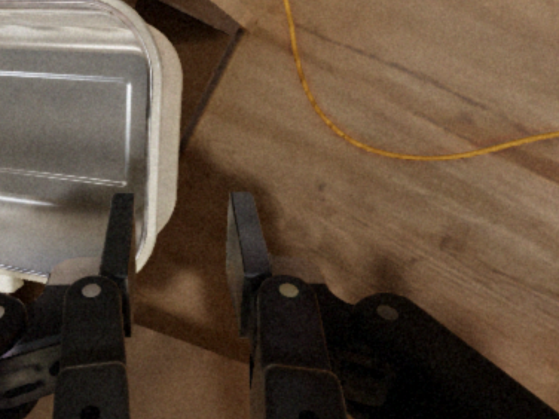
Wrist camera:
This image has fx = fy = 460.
further back: the point at (95, 332) or the point at (231, 153) ... the point at (231, 153)
the point at (167, 54) observed depth ... 19.2 cm
the point at (250, 135) depth value ... 66.0 cm
larger camera distance the point at (467, 315) or the point at (247, 329) ... the point at (467, 315)
the point at (106, 106) / the point at (247, 329) distance ... 15.8 cm
the point at (231, 153) to the point at (167, 54) straight line ... 47.6 cm
